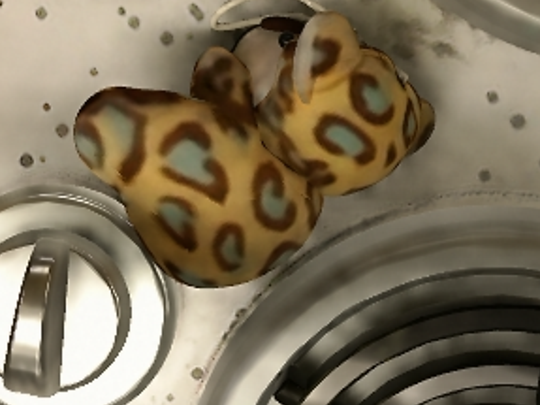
- Find the distance between pixel (441, 249) and the camera. No need to be exact.
- approx. 0.19m
- Find the distance between pixel (469, 272) and the camera. No need to be exact.
- approx. 0.19m
- Find the distance between pixel (166, 268) and the camera. No need to be exact.
- approx. 0.17m
- Find the distance between pixel (401, 153) and the camera. No need to be exact.
- approx. 0.18m
- Find the distance between pixel (224, 6) and the camera. No need to be exact.
- approx. 0.18m
